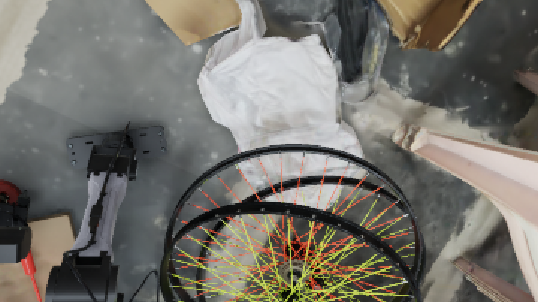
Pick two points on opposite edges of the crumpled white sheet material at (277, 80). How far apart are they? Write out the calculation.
Real span ≈ 30.2 cm
Opposite edges: (206, 104), (333, 63)
Span in the image = √((333 − 206)² + (104 − 63)²) = 133 px
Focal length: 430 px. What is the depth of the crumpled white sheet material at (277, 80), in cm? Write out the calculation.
Distance = focal length × real span / span in the image = 430 × 30.2 / 133 = 97.6 cm
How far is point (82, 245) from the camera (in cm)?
68.2
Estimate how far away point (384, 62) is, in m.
1.12
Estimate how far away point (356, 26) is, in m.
1.00
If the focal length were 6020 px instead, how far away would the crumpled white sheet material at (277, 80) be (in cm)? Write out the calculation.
Distance = focal length × real span / span in the image = 6020 × 30.2 / 133 = 1366.9 cm
